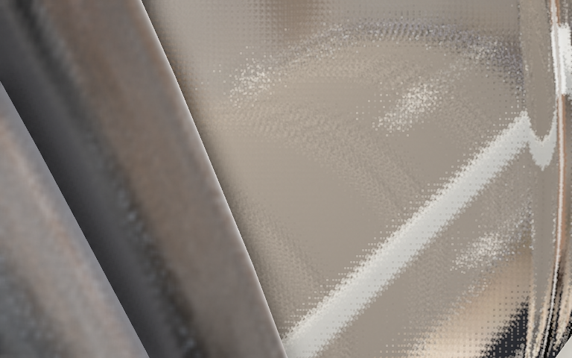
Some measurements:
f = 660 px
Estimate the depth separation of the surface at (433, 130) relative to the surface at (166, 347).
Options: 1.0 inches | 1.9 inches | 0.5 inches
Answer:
1.0 inches
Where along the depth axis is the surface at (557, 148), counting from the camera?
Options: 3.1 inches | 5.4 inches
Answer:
3.1 inches
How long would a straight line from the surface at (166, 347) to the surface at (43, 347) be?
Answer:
0.3 inches
